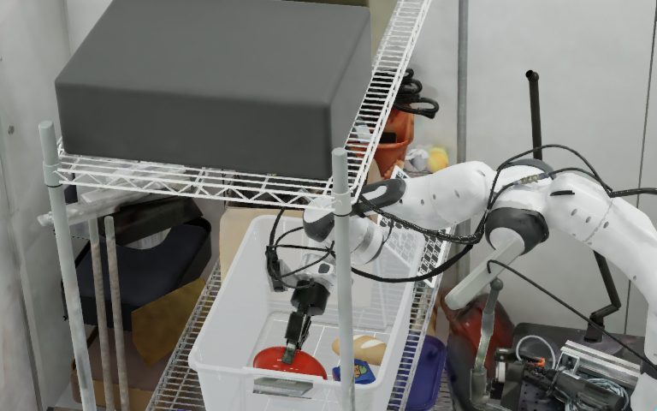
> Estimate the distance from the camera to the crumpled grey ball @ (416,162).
around 4.16m
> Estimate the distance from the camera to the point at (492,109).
around 4.11m
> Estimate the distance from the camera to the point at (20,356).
around 4.29m
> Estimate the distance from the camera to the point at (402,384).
around 4.04m
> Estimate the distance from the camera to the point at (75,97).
around 2.66m
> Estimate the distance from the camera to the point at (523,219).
around 3.01m
